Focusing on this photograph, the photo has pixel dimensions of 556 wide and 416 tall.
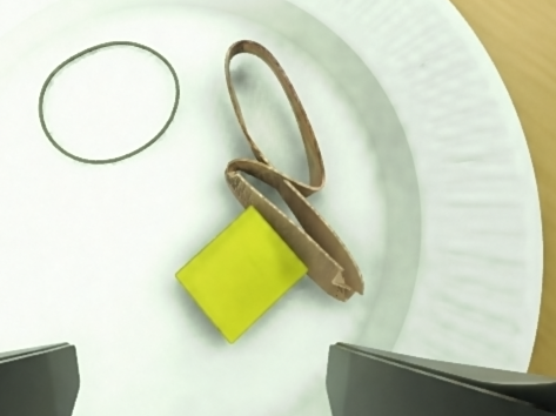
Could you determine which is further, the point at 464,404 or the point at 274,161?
the point at 274,161

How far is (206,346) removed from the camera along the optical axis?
0.173 metres

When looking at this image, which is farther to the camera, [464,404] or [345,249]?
[345,249]

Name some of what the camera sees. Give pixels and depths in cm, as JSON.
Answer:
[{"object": "yellow block", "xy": [255, 281], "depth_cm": 16.4}, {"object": "rubber band", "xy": [317, 252], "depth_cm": 16.5}]

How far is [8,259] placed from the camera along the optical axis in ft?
0.547

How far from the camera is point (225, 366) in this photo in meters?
0.173

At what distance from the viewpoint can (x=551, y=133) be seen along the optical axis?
0.195m

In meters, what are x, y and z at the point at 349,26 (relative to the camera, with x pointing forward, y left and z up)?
(0.171, -0.024, 0.062)

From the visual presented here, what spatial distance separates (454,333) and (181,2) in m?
0.138

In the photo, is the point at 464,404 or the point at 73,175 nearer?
the point at 464,404

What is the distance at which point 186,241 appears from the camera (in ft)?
0.572

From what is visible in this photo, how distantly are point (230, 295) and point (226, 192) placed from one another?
3.5cm

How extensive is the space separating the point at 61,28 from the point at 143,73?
34 mm

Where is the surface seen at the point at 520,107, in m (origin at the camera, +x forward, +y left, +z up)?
(0.194, -0.085, 0.038)

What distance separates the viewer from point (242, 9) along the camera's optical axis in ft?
0.583

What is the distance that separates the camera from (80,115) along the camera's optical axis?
17.3cm

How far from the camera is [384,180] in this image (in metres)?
0.181

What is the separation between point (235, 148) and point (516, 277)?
0.093 metres
